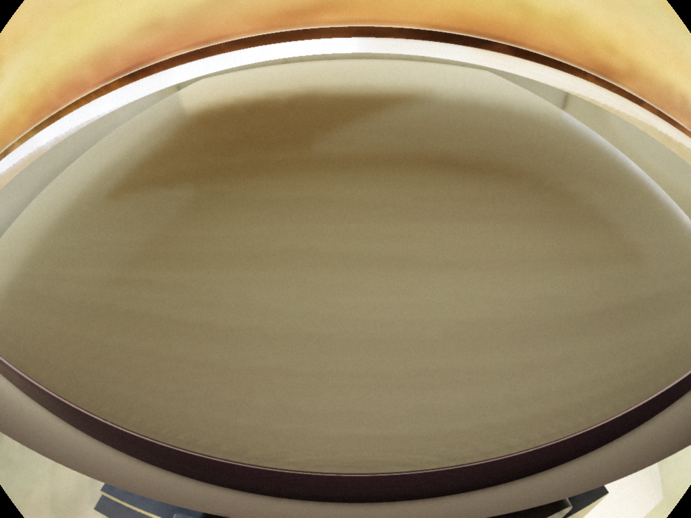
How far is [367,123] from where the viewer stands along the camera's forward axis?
0.099 m

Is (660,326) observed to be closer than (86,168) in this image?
Yes

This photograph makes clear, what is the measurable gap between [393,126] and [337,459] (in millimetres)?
101

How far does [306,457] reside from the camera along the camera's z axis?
2.7 cm

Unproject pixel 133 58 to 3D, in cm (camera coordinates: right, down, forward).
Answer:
(-3.8, -3.6, 3.2)

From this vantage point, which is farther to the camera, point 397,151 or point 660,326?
point 397,151

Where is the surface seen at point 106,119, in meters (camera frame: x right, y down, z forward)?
(-0.221, -0.129, 0.175)

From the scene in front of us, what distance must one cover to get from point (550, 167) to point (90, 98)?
0.137 m

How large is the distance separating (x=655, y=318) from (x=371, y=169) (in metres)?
0.080

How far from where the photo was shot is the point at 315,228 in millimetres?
56

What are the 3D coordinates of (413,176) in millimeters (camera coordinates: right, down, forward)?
(18, -21, 69)

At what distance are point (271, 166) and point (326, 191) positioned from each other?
2.3 centimetres

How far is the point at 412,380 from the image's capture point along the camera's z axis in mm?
34

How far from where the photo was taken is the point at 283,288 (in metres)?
0.045

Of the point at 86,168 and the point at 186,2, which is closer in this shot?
the point at 186,2

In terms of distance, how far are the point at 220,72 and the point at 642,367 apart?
15.82 inches

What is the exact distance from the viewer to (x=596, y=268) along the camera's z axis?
0.148 ft

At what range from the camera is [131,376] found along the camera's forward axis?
0.033 m

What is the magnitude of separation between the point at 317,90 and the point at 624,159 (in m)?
0.184

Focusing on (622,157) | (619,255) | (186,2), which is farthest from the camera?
(622,157)

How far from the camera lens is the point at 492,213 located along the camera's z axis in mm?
58

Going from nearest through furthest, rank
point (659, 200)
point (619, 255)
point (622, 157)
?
1. point (619, 255)
2. point (659, 200)
3. point (622, 157)

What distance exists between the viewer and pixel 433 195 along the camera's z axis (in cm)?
6.3
